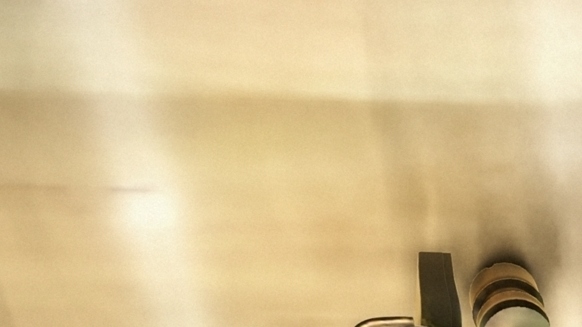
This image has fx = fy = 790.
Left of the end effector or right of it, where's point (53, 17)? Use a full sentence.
The lateral correction needed for point (53, 17) is to the left.
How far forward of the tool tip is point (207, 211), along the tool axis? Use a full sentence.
The forward distance from the fingertips along the approach axis to point (207, 211) is 1.4 centimeters.
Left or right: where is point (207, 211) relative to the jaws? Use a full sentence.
Point (207, 211) is positioned to the gripper's left.
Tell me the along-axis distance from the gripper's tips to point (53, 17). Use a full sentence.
The approach depth from the fingertips to point (53, 17) is about 1.4 centimeters.
